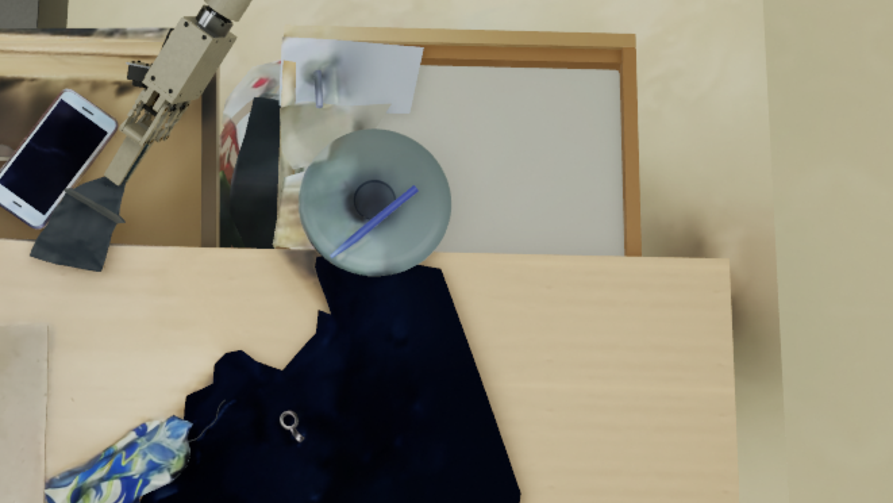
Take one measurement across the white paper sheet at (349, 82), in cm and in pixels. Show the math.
Actual size ≈ 7.7 cm
Edges: (348, 105), (352, 42)
Apparent size = √((352 − 348)² + (105 − 42)²) = 63 px
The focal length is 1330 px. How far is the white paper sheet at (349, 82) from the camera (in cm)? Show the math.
Depth = focal length × actual size ÷ apparent size = 1330 × 7.7 ÷ 63 = 162.6 cm
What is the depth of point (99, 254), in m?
1.462
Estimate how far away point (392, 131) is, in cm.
150.9
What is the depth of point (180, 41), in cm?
134.8
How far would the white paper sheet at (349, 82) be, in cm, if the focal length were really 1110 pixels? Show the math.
Depth = focal length × actual size ÷ apparent size = 1110 × 7.7 ÷ 63 = 135.7 cm
